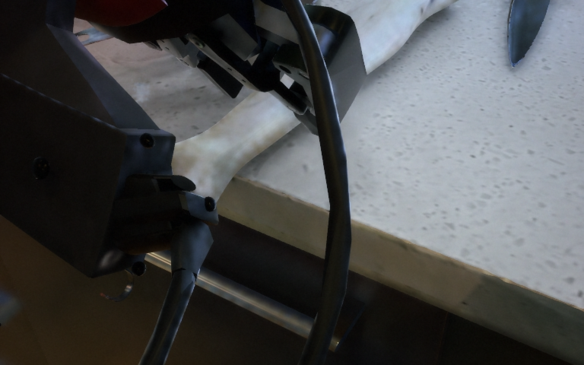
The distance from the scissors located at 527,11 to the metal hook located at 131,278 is 32.7 cm.
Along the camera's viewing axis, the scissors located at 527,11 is 45.0 cm out.
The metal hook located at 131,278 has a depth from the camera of 45.8 cm.
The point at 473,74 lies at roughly 40.4 cm from the camera.
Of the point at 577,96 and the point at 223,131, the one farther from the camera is the point at 577,96.
